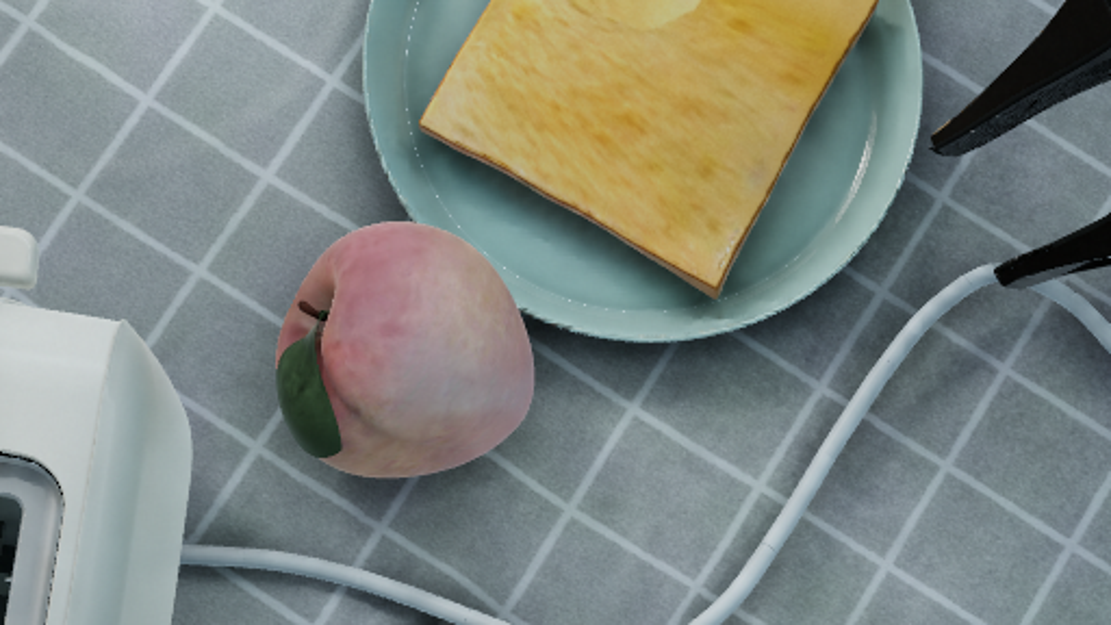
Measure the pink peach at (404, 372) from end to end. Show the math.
Real size ≈ 7.8 cm
Endpoints: (404, 221), (404, 476)
Size in pixels = 476 - 221 = 255 px
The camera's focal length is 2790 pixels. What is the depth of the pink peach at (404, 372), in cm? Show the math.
Distance from the camera = focal length · real size / size in pixels = 2790 · 7.8 / 255 = 85.3 cm
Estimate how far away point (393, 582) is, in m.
0.881
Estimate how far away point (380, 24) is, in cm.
91.8
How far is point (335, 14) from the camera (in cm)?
93.3
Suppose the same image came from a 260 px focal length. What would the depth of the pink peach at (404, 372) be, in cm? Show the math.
Distance from the camera = focal length · real size / size in pixels = 260 · 7.8 / 255 = 8.0 cm
